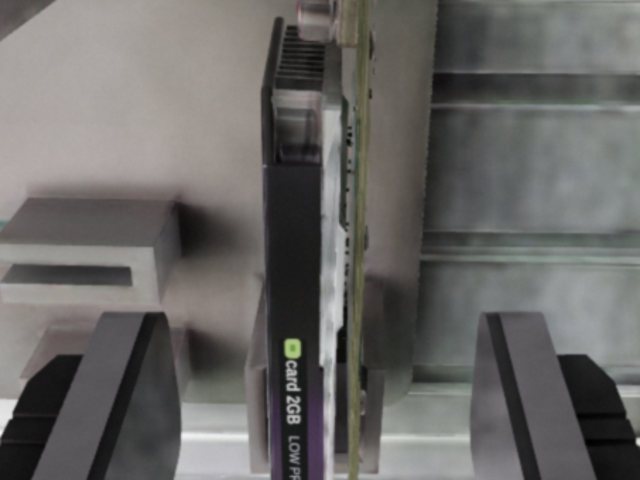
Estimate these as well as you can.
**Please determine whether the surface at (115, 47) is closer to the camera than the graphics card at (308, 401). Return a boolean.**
false

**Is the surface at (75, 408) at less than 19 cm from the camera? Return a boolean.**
true

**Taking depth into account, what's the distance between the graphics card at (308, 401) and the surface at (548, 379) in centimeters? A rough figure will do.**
Somewhere around 7 cm.

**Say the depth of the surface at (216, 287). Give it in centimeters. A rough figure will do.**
The depth is 24 cm.

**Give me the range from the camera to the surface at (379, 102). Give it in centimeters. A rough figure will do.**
Somewhere near 21 cm.

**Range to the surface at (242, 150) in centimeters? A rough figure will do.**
22 cm, roughly.

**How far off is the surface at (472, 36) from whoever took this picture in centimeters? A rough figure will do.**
About 22 cm.

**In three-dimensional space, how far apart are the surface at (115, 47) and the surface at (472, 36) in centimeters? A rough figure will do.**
About 8 cm.

